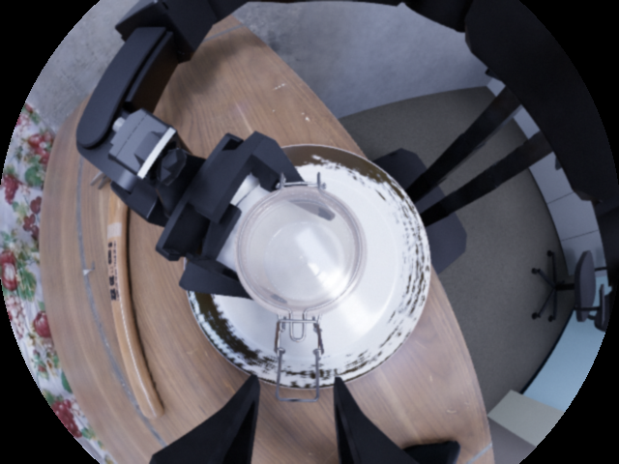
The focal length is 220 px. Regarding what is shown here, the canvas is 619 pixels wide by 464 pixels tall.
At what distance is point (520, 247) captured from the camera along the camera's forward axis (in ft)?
3.544

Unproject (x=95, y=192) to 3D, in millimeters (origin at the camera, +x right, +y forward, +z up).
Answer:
(-387, 247, 71)

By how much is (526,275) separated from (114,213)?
7.020 feet

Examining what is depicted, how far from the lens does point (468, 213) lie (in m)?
1.138

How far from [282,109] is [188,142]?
14.4 centimetres

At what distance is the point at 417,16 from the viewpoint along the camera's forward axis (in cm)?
59.6

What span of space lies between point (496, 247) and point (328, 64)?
1527 mm

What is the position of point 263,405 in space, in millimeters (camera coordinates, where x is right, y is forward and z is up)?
(-52, 186, -198)

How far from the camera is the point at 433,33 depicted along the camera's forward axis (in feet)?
2.352

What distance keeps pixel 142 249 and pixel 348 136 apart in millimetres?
309

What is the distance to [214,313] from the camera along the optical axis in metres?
0.201

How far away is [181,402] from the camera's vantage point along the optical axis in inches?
7.17

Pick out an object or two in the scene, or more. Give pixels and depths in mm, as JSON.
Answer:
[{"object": "clear container", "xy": [317, 240], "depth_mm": 114}, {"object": "hammer", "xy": [127, 331], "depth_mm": 179}]

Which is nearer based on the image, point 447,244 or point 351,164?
point 351,164

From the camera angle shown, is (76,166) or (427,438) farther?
(76,166)

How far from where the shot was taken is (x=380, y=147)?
1231 millimetres

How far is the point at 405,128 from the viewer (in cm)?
127.0

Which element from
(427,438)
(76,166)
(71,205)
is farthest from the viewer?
(76,166)
